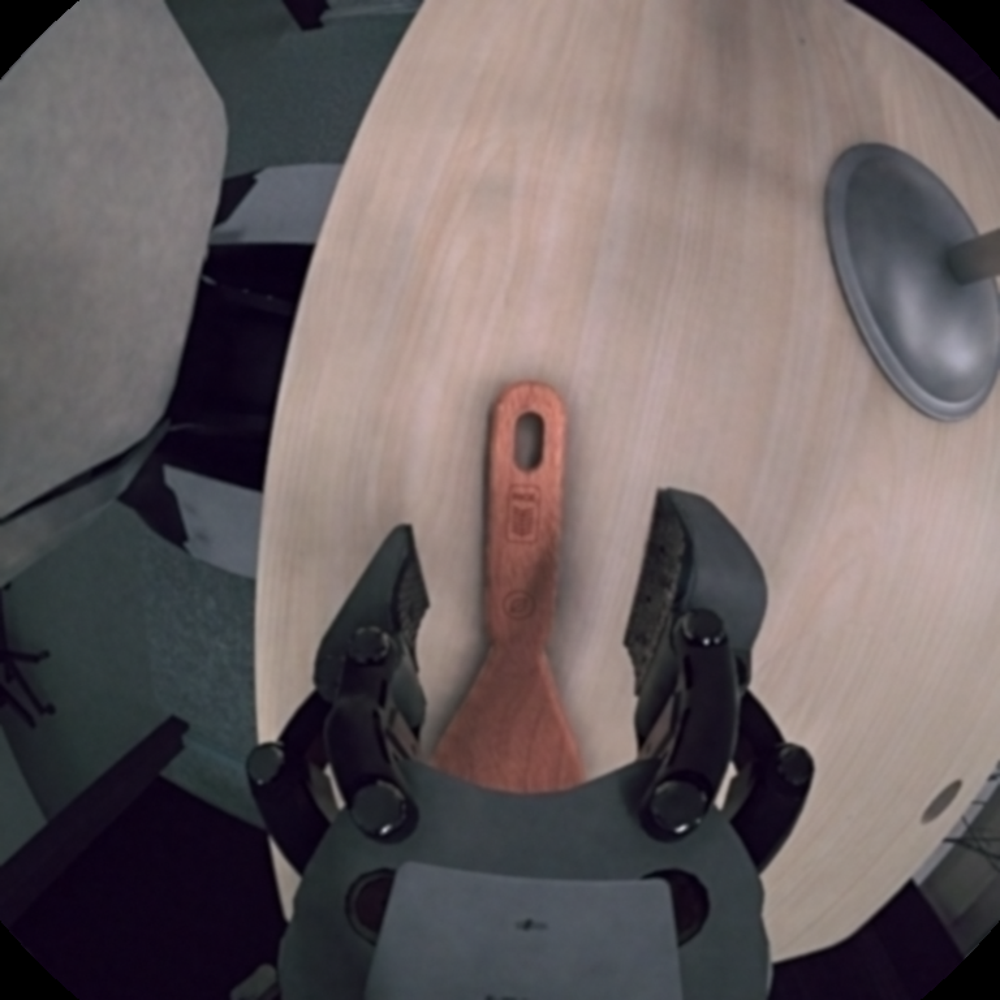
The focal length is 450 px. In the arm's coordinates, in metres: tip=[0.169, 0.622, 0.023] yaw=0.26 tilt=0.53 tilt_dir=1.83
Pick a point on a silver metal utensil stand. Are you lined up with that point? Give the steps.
Silver metal utensil stand: pixel (906, 242)
Where the gripper would land: (530, 512)
Gap right in the picture ≈ 0.174 m
Gap up in the picture ≈ 0.116 m
Picture right, in the arm's axes = (cos(yaw), sin(yaw)) = (cos(0.26), sin(0.26)) = (0.966, 0.257)
Picture up, in the arm's axes = (-sin(yaw), cos(yaw)) = (-0.257, 0.966)
Move = gap right × picture right + gap up × picture up = 0.174 × (0.966, 0.257) + 0.116 × (-0.257, 0.966) = (0.138, 0.157) m
Target = tip + move = (0.169, 0.622) + (0.138, 0.157) = (0.307, 0.779) m
Length of the move = √(0.138² + 0.157²) = 0.209 m
Lined up (within 0.02 m)? 0.209 ≥ 0.02, so no
